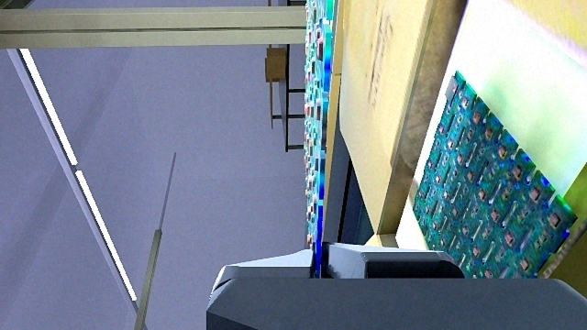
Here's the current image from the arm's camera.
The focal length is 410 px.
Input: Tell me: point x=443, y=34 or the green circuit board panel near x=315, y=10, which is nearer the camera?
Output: The green circuit board panel near x=315, y=10
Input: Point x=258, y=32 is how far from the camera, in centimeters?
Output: 107.0 cm
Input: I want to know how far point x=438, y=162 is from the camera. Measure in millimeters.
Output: 310 mm
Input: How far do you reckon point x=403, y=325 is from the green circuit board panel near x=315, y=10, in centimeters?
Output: 9.7 cm
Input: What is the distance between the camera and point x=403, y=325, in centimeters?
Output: 6.9 cm
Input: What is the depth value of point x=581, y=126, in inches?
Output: 6.8 in
